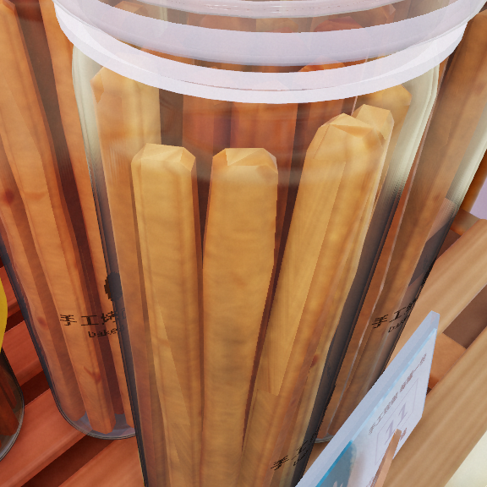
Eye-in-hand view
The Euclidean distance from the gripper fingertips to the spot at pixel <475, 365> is 20 centimetres.
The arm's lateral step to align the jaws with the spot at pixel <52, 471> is 7 centimetres to the left.
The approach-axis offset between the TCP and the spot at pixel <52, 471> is 5 centimetres.
